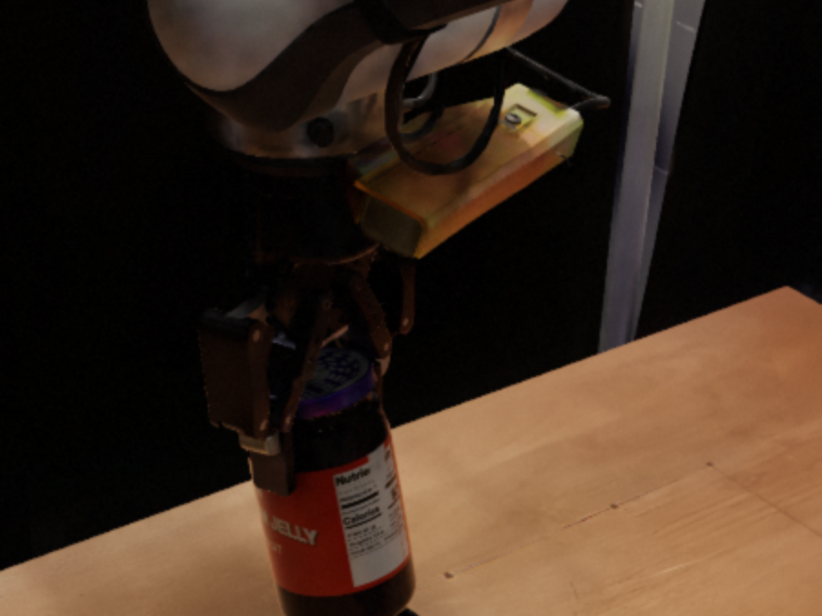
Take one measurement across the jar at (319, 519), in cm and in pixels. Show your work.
Physical size ~ 7.2 cm
Endpoints: (262, 531), (404, 503)
Size in the image = sqrt((404 - 262)**2 + (531 - 503)**2) = 145 px
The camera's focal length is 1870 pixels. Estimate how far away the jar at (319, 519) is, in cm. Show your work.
Distance from the camera = focal length * physical size / size in the image = 1870 * 7.2 / 145 = 92.9 cm
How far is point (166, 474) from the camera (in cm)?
154.0
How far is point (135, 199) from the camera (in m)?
1.389
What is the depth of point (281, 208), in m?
0.819
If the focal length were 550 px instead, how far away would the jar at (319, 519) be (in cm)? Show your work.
Distance from the camera = focal length * physical size / size in the image = 550 * 7.2 / 145 = 27.3 cm
